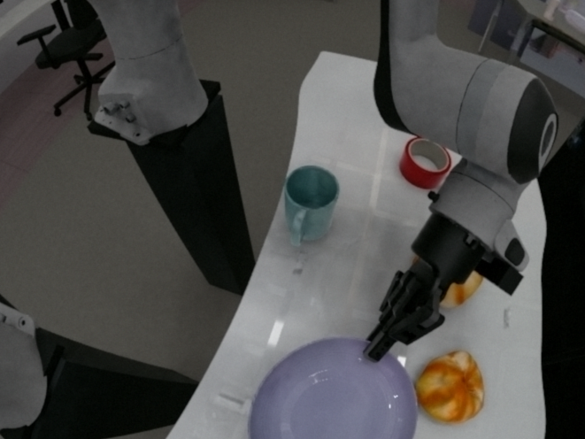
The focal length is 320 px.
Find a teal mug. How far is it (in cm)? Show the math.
Pixel: (313, 194)
Edge pixels: (311, 165), (311, 239)
Span in the image = 239 - 165 = 74 px
True span ≈ 11.3 cm
Distance from the camera = focal length · true span / span in the image = 320 · 11.3 / 74 = 48.9 cm
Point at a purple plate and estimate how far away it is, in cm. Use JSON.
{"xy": [316, 407], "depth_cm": 31.1}
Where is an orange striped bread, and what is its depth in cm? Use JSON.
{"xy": [448, 399], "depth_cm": 32.2}
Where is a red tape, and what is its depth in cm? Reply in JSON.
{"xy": [430, 150], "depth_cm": 57.6}
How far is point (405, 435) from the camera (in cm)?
29.3
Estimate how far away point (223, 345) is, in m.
0.416
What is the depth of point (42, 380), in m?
0.272
